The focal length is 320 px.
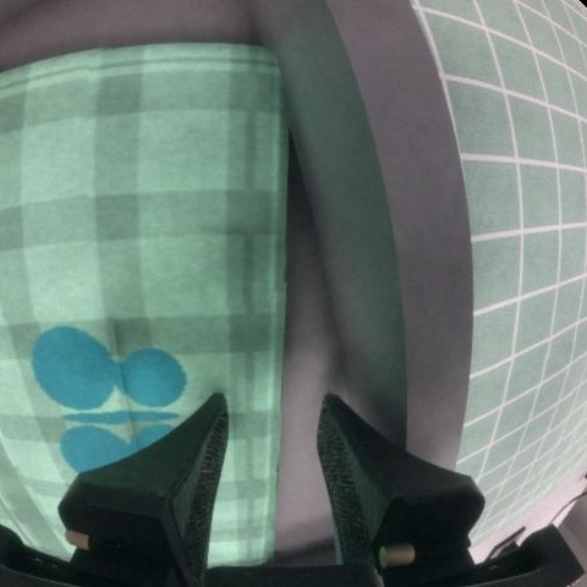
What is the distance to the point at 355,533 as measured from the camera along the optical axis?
0.197 feet

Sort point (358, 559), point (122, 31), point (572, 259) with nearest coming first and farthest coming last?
point (358, 559) < point (122, 31) < point (572, 259)

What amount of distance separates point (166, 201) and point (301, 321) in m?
0.064

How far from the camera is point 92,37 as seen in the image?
7.2cm

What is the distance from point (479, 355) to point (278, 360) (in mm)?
119

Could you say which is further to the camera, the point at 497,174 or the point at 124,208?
the point at 497,174

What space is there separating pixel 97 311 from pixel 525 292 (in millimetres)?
214

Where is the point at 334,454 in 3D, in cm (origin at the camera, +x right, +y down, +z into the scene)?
(1.4, 5.0, 9.0)

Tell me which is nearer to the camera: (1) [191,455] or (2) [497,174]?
(1) [191,455]

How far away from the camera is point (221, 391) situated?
0.360ft

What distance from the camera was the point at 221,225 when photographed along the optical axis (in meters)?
0.094

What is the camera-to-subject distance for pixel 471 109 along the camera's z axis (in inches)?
4.69

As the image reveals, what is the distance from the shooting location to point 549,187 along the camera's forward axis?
14.3cm

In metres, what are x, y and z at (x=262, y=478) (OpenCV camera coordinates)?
(-0.013, 0.084, 0.126)

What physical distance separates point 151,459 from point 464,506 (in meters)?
0.068

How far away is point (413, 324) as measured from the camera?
0.223ft

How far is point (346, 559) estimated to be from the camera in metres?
0.062

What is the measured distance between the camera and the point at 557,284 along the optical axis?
164 mm

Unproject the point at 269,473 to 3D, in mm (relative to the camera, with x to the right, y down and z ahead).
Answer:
(-10, 82, 128)

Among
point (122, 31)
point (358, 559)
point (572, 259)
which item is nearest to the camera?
point (358, 559)

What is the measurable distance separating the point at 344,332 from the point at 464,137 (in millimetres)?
108

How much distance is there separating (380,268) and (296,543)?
0.191 meters

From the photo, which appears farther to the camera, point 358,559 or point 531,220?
point 531,220
